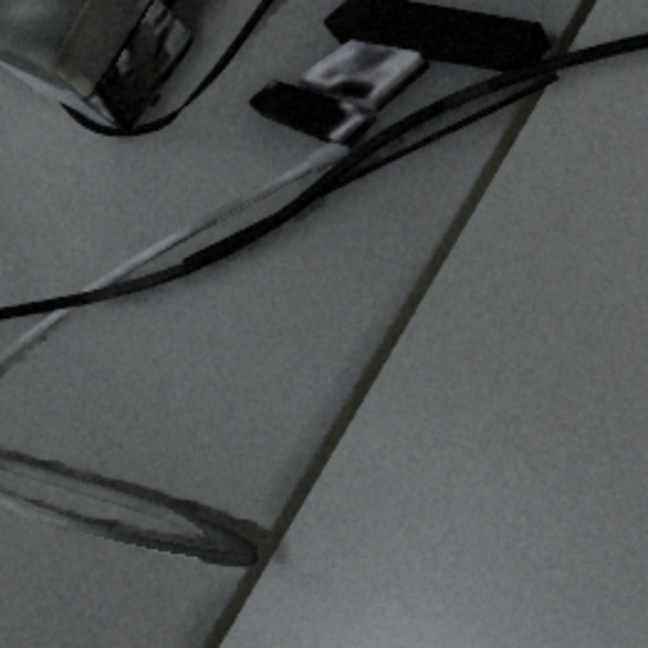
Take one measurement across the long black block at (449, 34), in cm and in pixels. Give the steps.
Actual size ≈ 9.8 cm
Endpoints: (329, 15), (548, 51)
Size in pixels = sqrt((548 - 329)^2 + (51 - 15)^2) = 222 px
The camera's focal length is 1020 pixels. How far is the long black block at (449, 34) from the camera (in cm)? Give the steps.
Depth = focal length * actual size / size in pixels = 1020 * 9.8 / 222 = 45.0 cm
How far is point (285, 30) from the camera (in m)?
0.477
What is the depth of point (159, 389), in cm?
42.6
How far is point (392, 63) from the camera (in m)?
0.431
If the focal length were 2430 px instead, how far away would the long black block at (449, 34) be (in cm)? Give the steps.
Depth = focal length * actual size / size in pixels = 2430 * 9.8 / 222 = 107.3 cm
